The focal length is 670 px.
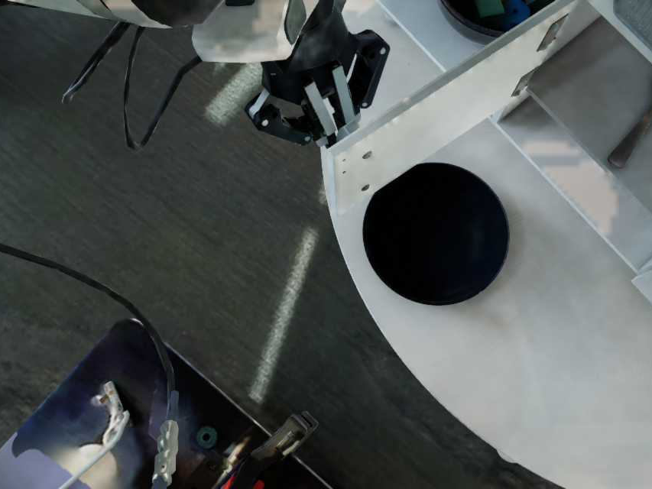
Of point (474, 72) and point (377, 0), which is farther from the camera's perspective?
point (377, 0)

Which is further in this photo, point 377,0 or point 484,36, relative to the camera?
point 377,0

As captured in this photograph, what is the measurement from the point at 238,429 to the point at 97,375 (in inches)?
5.83

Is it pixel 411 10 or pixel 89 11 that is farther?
pixel 411 10

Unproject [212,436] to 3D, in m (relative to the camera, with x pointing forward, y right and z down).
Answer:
(0.647, -0.108, 0.184)

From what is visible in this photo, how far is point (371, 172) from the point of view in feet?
1.985

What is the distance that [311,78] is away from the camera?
529 mm

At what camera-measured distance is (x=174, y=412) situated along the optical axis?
440 mm

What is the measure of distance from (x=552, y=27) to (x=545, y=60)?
0.159 meters

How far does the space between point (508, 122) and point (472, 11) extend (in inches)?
5.71

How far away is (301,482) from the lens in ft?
2.098

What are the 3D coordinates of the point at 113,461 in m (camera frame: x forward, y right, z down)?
(0.646, -0.202, 0.206)

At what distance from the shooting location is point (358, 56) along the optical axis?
0.569m

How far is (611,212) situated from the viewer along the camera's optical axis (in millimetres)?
775

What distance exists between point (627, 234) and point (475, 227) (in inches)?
6.96

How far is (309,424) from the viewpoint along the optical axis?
683 mm

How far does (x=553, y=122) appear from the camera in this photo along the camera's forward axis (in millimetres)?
801

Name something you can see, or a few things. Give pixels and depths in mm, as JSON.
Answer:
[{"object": "black bowl", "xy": [435, 212], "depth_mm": 853}]
